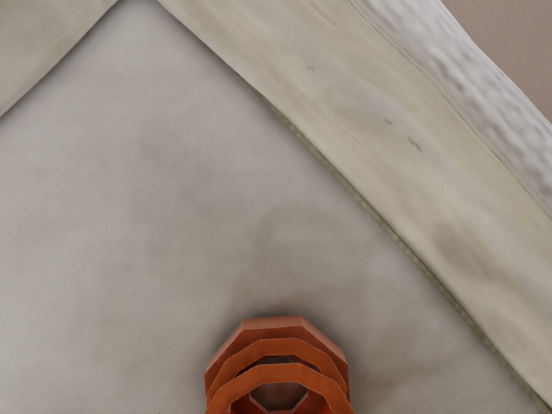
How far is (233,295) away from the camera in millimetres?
218

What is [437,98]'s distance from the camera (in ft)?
0.353

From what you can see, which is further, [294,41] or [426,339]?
[426,339]

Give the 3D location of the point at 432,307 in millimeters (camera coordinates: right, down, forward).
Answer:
(43, 28, 217)

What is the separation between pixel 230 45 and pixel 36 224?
7.6 centimetres

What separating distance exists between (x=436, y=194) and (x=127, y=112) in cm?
9.4

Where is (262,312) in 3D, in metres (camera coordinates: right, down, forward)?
(-0.004, 0.029, 0.218)

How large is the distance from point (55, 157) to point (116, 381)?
0.065 metres

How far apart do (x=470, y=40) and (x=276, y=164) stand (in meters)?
0.137

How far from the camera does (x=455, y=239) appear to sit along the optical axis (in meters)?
0.175

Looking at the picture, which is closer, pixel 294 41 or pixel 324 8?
pixel 324 8

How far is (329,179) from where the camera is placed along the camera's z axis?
0.709ft

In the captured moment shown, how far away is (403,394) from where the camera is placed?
0.219 meters

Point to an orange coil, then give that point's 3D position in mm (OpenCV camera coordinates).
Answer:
[226,378], at (-12, 41, 188)

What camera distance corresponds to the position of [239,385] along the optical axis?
165mm

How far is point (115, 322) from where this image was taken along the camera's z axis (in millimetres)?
219

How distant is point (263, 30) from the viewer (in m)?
0.155

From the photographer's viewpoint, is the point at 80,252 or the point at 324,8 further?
the point at 80,252
